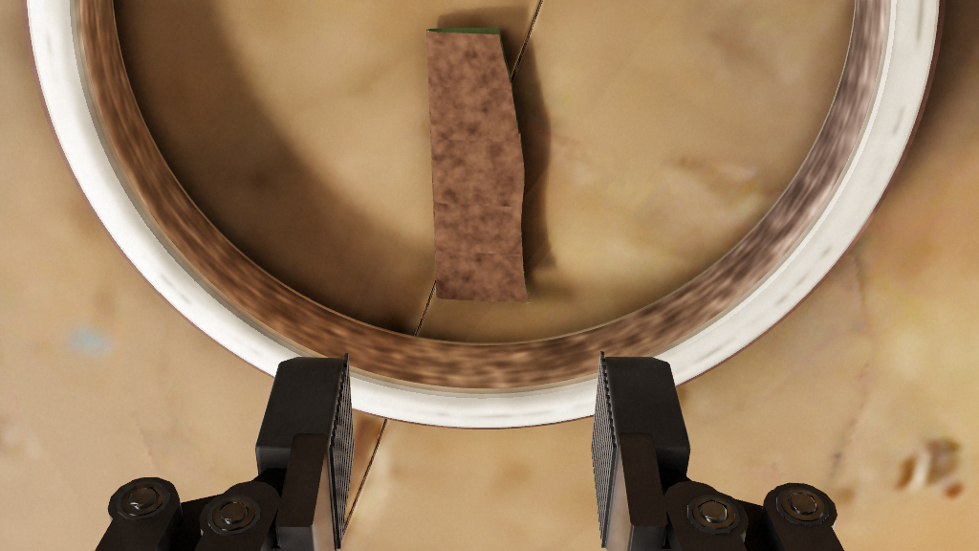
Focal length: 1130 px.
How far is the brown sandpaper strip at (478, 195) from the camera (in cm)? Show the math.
True size: about 5.8 cm
Endpoints: (472, 27), (483, 301)
Apparent size = sqrt((483 - 472)^2 + (301 - 27)^2) = 274 px
Distance = focal length * true size / apparent size = 1130 * 5.8 / 274 = 23.9 cm
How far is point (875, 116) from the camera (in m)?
0.20
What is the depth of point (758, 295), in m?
0.22
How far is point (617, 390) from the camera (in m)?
0.14
